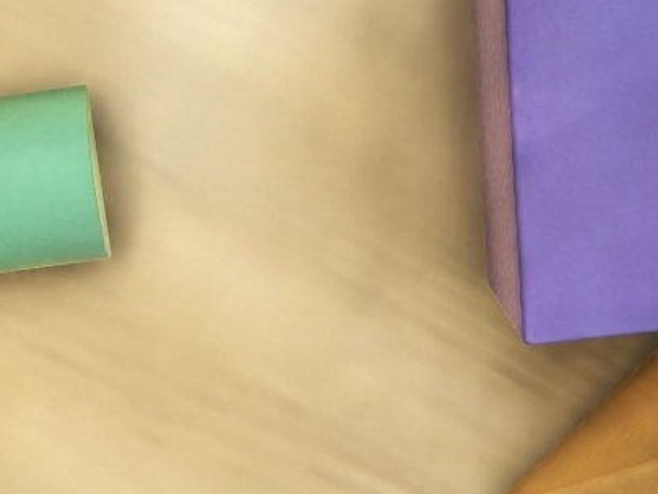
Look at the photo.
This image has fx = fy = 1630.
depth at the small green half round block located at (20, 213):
0.320 m.
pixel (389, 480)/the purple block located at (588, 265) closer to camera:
The purple block located at (588, 265).
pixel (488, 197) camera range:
0.341 m.
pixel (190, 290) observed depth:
0.347 m.
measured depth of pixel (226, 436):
0.357 m.
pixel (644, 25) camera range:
0.304 m.
